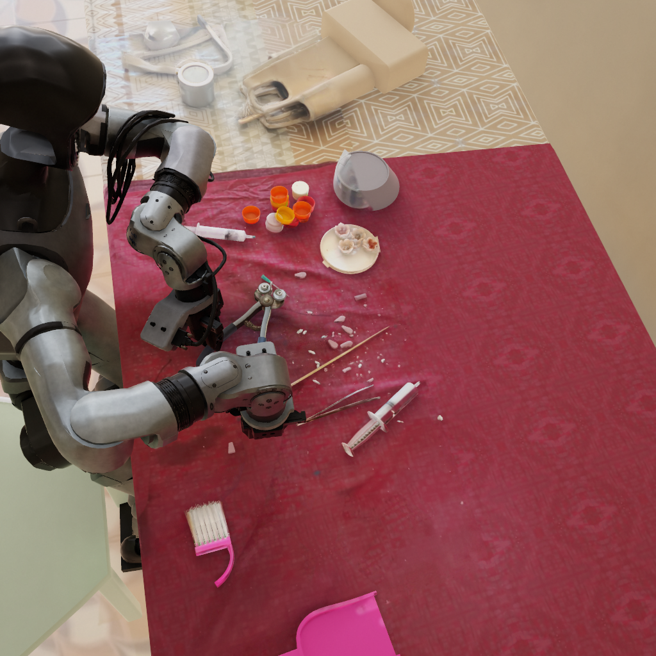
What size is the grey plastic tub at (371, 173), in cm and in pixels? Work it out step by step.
Physical span ≈ 11.6 cm
Edge pixels: (334, 175), (398, 187)
Span in the image = sqrt((398 - 334)^2 + (187 - 175)^2) = 65 px
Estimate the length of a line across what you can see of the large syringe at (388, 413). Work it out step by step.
Physical span ≈ 14.0 cm
Edge pixels: (342, 447), (418, 392)
Span in the image = sqrt((418 - 342)^2 + (447 - 392)^2) = 94 px
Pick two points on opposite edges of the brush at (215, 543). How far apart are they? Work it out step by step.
Physical span ≈ 4.6 cm
Edge pixels: (194, 549), (230, 539)
Span in the image = sqrt((230 - 194)^2 + (549 - 539)^2) = 37 px
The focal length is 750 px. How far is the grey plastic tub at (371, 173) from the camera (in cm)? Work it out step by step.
Distance = focal length * physical span / span in the image = 750 * 11.6 / 65 = 133.8 cm
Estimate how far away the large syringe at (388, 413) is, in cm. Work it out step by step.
Distance = focal length * physical span / span in the image = 750 * 14.0 / 94 = 111.7 cm
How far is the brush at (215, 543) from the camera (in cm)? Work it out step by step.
Distance = focal length * physical span / span in the image = 750 * 4.6 / 37 = 93.2 cm
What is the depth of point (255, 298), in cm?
114.2
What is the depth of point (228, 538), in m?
0.953
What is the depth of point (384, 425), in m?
1.039
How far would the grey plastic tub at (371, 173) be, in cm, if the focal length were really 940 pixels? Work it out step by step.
Distance = focal length * physical span / span in the image = 940 * 11.6 / 65 = 167.8 cm
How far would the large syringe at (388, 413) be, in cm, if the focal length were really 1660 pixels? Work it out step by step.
Distance = focal length * physical span / span in the image = 1660 * 14.0 / 94 = 247.2 cm
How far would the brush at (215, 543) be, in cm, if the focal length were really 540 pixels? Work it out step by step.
Distance = focal length * physical span / span in the image = 540 * 4.6 / 37 = 67.1 cm
